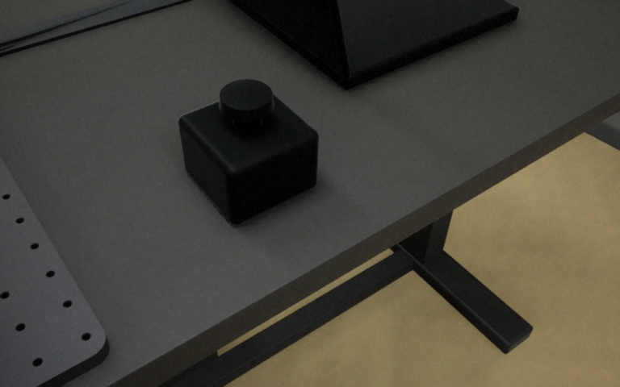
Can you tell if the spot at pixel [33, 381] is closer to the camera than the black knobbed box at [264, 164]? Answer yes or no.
Yes.
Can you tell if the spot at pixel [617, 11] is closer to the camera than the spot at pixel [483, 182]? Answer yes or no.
No.
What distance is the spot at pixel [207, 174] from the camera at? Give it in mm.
~462 millimeters.
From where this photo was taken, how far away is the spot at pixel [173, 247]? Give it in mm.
~450 millimeters.
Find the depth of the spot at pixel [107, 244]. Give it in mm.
~450 millimeters.
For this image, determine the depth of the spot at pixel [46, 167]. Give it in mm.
~508 millimeters.
